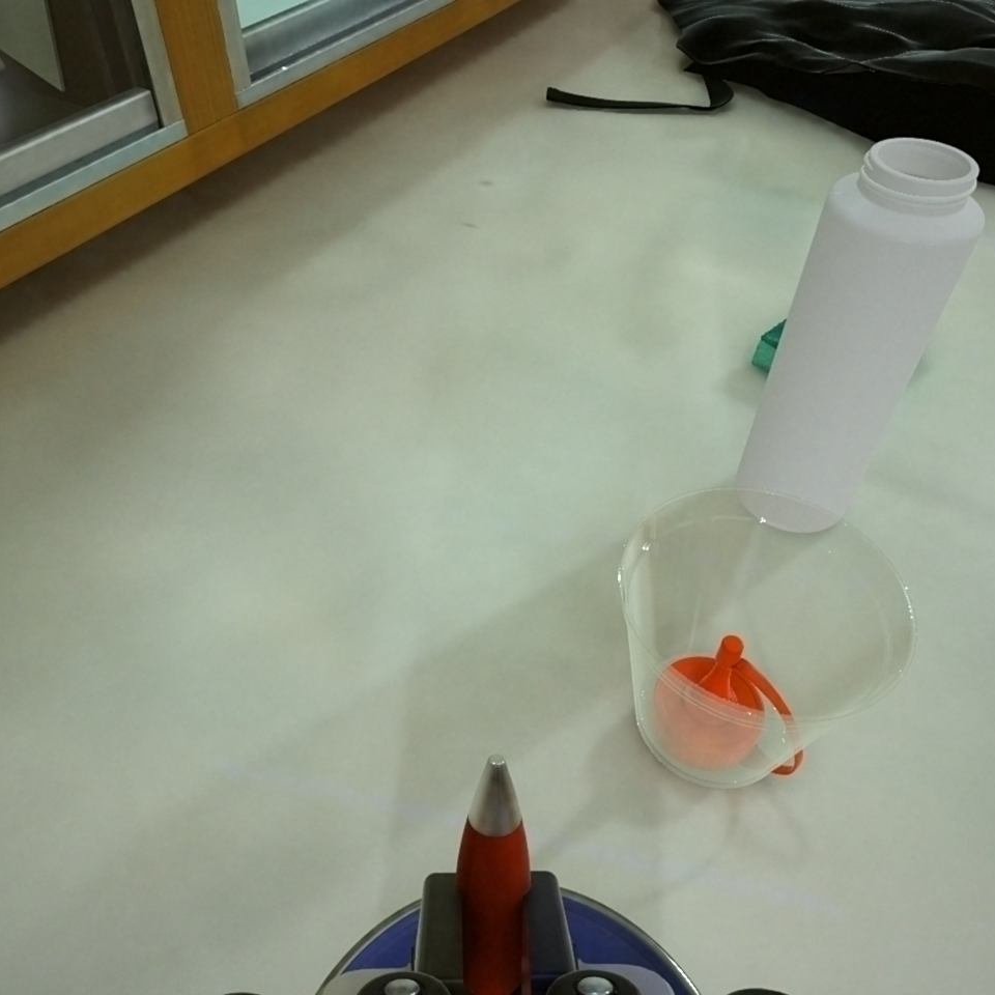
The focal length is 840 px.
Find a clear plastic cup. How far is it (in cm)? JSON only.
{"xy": [704, 552], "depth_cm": 31.2}
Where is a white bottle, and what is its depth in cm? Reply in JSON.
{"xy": [860, 371], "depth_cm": 32.2}
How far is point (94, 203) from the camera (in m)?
0.417
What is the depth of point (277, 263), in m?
0.548
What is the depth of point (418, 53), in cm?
59.5
